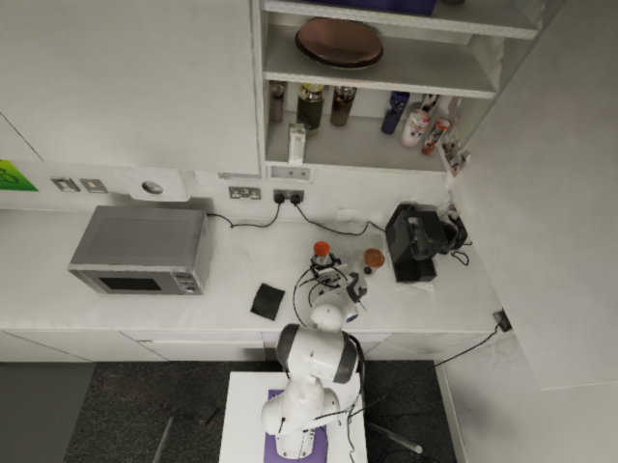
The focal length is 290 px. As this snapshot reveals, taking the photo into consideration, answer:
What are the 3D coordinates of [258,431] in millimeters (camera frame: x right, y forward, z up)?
(-208, 1204, -823)

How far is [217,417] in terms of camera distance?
5.944 ft

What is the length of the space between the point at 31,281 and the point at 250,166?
3.872 feet

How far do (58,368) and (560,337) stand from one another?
254.3 centimetres

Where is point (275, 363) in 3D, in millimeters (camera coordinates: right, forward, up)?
(-229, 2012, -904)

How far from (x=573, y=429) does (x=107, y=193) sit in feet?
7.15

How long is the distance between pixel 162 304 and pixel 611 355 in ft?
4.53

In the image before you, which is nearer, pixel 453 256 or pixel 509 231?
pixel 509 231

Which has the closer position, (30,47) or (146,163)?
(30,47)

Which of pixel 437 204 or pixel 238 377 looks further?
pixel 437 204

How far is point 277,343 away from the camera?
758mm

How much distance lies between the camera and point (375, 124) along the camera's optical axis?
1002 millimetres

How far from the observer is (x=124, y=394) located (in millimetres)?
1825

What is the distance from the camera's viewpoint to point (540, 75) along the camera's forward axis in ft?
1.94

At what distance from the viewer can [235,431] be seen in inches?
47.14

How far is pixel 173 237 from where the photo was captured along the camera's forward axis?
3.814ft

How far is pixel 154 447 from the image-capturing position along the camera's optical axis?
1703 mm
